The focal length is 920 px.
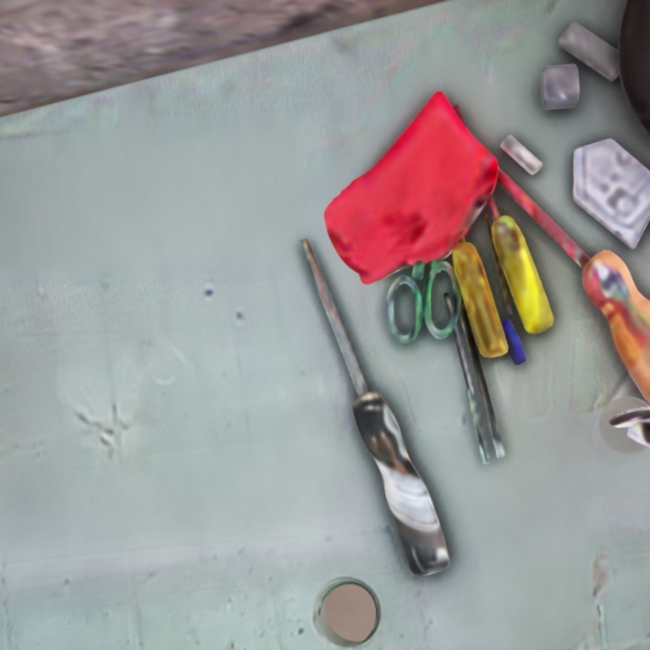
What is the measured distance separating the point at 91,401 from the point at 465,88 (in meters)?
0.350

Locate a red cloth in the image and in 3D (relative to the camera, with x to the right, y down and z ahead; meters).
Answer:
[415, 196], at (0.062, -0.088, 0.627)

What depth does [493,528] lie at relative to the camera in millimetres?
588

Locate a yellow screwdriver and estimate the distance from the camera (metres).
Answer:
(512, 253), 0.605 metres

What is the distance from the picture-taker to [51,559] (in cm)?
64.4

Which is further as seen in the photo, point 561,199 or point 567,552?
point 561,199

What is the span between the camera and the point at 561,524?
58.0 centimetres

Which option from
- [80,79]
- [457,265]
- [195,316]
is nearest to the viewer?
[457,265]

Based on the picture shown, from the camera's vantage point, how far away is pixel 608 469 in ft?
1.906

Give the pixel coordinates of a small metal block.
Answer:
(564,78)

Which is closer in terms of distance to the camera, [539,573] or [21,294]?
[539,573]

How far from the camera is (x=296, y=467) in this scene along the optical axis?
62.3 centimetres

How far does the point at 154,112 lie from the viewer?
703 millimetres

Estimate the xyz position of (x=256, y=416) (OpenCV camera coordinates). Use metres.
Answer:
(-0.047, 0.064, 0.636)

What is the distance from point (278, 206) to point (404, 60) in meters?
0.141

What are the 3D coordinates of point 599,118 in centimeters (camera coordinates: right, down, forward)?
(18.9, -14.2, 63.0)

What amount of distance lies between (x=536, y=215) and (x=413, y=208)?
3.23 inches

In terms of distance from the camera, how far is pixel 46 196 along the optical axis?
0.707m

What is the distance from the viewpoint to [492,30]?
661 millimetres

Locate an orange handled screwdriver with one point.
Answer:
[601,281]

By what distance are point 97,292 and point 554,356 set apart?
0.332m
